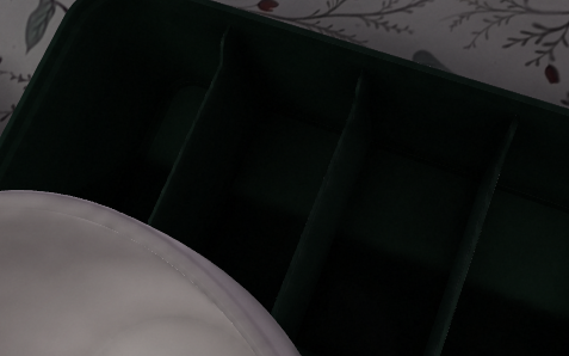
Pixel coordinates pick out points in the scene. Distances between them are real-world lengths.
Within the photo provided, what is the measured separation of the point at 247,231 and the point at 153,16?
0.111m

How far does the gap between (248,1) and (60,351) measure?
8.77 inches

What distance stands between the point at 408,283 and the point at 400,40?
0.411ft

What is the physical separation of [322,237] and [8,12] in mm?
242

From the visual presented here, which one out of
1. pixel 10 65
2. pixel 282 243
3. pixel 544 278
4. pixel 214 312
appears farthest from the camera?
pixel 10 65

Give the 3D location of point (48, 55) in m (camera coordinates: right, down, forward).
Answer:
(-0.094, -0.049, 0.233)

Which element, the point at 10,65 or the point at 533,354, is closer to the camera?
the point at 533,354

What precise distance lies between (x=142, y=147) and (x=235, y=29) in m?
0.105

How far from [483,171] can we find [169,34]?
160 mm

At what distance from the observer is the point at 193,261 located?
0.281ft

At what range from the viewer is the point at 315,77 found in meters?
0.241

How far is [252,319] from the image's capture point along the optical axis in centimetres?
8.2

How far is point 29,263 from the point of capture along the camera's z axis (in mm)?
127

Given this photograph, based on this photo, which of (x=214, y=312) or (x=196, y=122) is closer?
(x=214, y=312)

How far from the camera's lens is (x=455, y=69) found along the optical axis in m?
0.286

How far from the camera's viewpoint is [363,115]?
0.781 feet

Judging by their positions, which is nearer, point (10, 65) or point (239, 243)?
point (239, 243)

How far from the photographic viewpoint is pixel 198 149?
24.1 centimetres

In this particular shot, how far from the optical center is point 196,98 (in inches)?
12.13

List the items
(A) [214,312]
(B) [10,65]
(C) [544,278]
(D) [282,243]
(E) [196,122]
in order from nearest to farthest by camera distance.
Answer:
(A) [214,312] → (E) [196,122] → (C) [544,278] → (D) [282,243] → (B) [10,65]

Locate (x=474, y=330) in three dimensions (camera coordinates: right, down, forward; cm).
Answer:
(8.5, 6.8, 25.6)

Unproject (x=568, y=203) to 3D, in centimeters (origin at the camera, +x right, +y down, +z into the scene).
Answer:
(13.1, 1.2, 25.7)

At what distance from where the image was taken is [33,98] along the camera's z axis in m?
0.234
